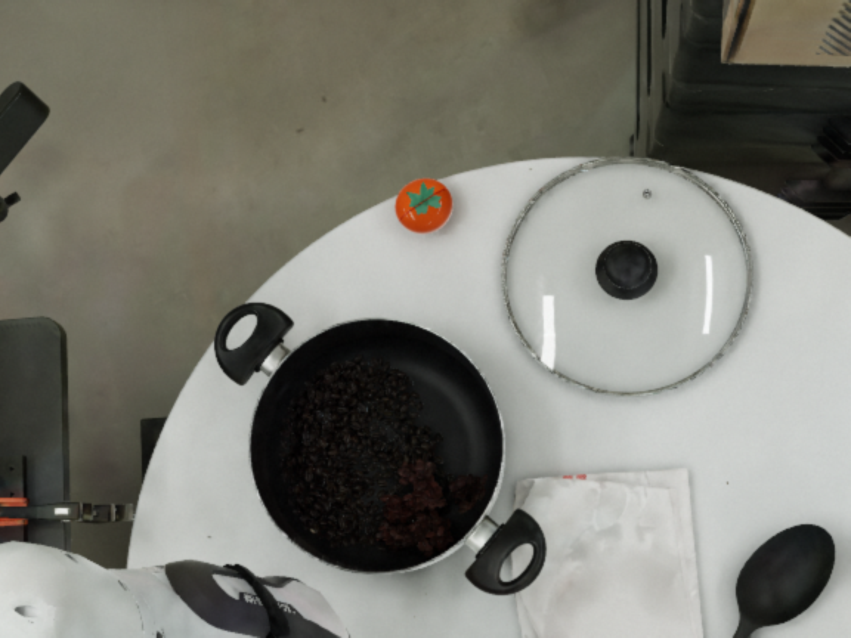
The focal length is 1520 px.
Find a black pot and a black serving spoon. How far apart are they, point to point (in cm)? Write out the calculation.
Black pot: at (466, 427), depth: about 152.5 cm
Black serving spoon: at (792, 561), depth: about 144.1 cm
Gap in the image plane: about 32.4 cm
Depth gap = 152.5 - 144.1 = 8.4 cm
Straight-line distance = sqrt(gap in the image plane^2 + depth gap^2) = sqrt(32.4^2 + 8.4^2) = 33.5 cm
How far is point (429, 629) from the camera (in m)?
1.498
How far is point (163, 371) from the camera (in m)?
2.358
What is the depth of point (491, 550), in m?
1.397
